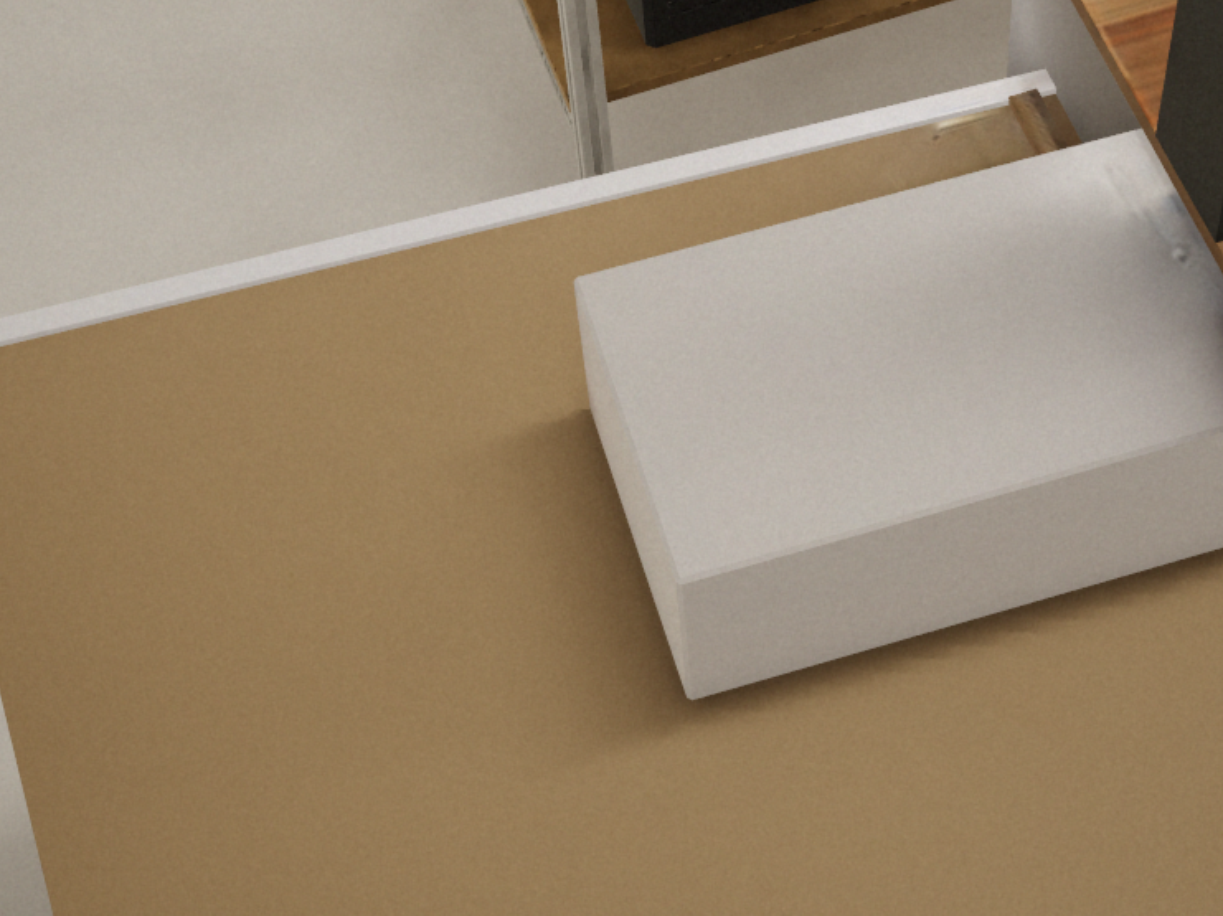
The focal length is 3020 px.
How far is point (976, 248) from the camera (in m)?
1.314
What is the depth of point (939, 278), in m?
1.305
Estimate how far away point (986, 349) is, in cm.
128.3
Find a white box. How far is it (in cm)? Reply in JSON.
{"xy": [1088, 395], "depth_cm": 126.8}
